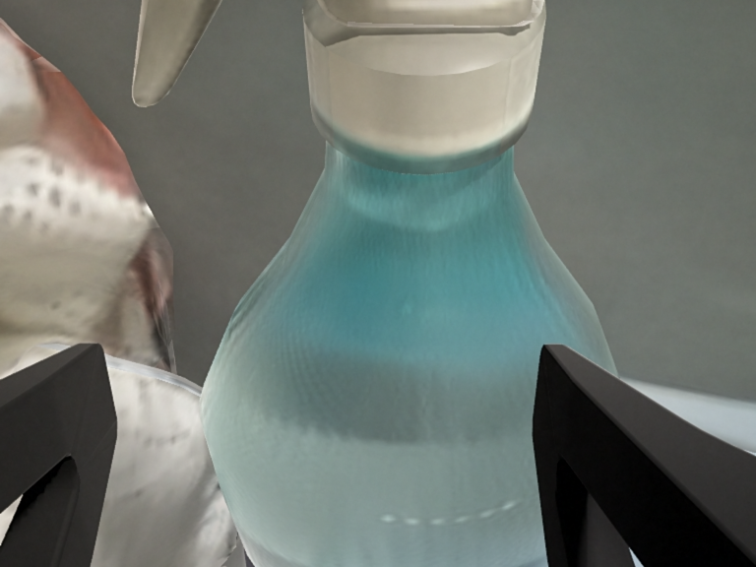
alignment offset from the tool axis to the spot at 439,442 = Right by 1.8cm, down by 4.0cm
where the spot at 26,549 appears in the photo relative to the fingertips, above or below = Below
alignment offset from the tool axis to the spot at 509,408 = Right by 3.1cm, down by 3.4cm
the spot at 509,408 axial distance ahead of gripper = 3.7cm
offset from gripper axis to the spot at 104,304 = Left by 8.4cm, down by 8.7cm
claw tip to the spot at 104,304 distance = 19.8cm
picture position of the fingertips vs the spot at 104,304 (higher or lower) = Lower
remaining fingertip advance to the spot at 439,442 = 3.5cm
